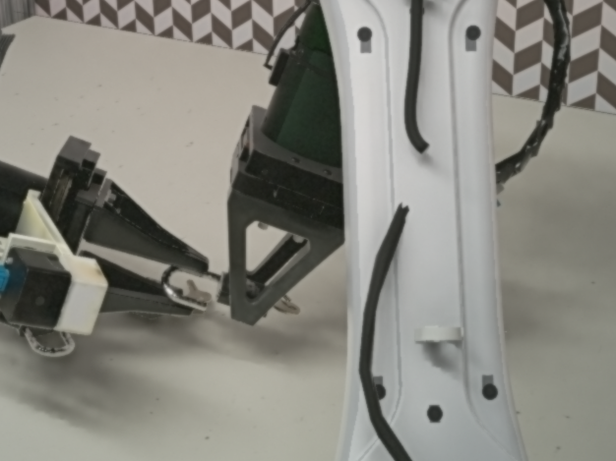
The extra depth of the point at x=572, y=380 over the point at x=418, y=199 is 14.0in.
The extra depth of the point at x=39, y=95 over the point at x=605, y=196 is 8.7in.
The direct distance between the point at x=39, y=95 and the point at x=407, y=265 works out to 33.4in.
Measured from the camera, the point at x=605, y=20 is 44.1in away.
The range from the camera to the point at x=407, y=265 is 15.4in.
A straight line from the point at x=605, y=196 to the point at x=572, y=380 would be 9.8in long.
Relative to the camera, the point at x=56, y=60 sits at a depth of 50.2in.
